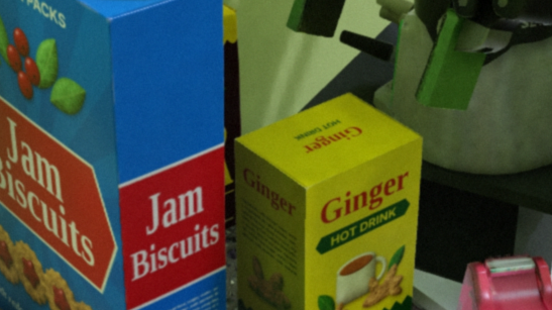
please estimate depth for the surface at [213, 52]
[cm] Answer in JSON.
Answer:
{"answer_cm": 50.0}
What's the spatial distance between the surface at [213, 52] and the surface at [208, 239], in cm? Answer in JSON.
Answer:
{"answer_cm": 8.6}
Need to know if the small yellow box near [348, 245] is further from the camera than the surface at [545, 144]. Answer in JSON.
Answer:
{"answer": false}
